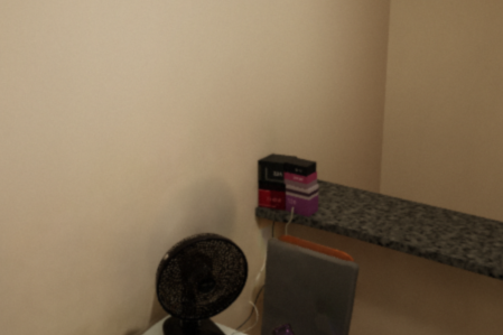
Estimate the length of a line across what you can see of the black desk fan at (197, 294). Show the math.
True size ≈ 32.7 cm
Opposite edges: (159, 301), (244, 287)
Size in the image = √((244 - 159)² + (301 - 287)²) = 86 px
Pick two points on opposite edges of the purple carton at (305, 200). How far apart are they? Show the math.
True size ≈ 15.2 cm
Opposite edges: (285, 200), (318, 200)
Size in the image = 318 - 285 = 33 px
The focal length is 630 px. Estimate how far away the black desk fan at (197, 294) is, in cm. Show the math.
Depth = focal length × true size / size in the image = 630 × 32.7 / 86 = 239.5 cm
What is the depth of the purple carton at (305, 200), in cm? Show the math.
Depth = focal length × true size / size in the image = 630 × 15.2 / 33 = 290.2 cm
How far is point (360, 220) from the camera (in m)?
2.87
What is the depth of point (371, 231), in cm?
275.8
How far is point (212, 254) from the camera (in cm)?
221.8
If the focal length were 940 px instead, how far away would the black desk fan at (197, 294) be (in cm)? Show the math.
Depth = focal length × true size / size in the image = 940 × 32.7 / 86 = 357.4 cm
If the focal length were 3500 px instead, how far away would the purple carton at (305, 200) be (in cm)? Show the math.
Depth = focal length × true size / size in the image = 3500 × 15.2 / 33 = 1612.1 cm
